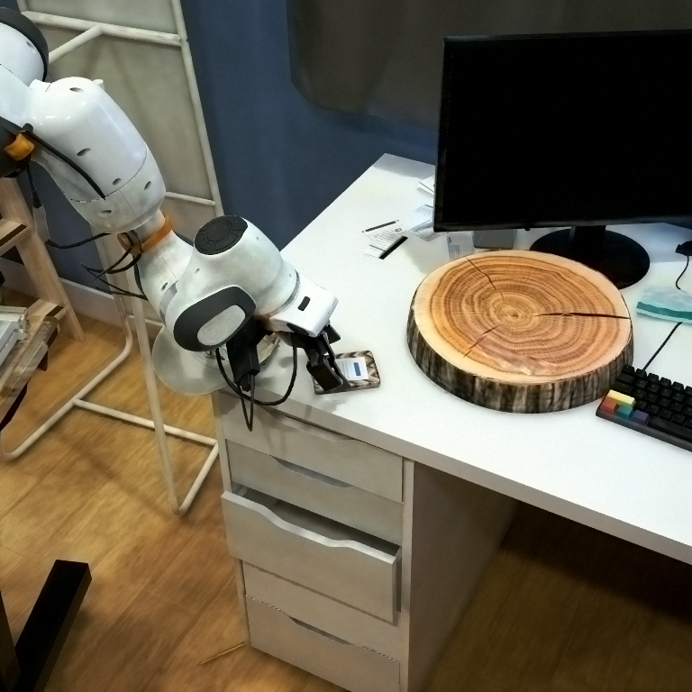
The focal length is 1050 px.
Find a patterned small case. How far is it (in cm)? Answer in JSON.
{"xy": [367, 385], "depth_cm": 159.1}
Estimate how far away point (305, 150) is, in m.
2.293
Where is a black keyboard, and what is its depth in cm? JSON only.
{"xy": [638, 401], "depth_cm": 153.0}
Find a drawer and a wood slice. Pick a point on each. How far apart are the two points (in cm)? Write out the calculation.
Drawer: pixel (338, 504), depth ≈ 170.4 cm
Wood slice: pixel (513, 319), depth ≈ 161.7 cm
Offset in the image plane ≈ 40.1 cm
Depth offset = 170.4 − 161.7 = 8.7 cm
Total distance = √(offset in the image plane² + depth offset²) = √(40.1² + 8.7²) = 41.0 cm
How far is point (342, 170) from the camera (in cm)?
227.4
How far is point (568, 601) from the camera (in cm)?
220.5
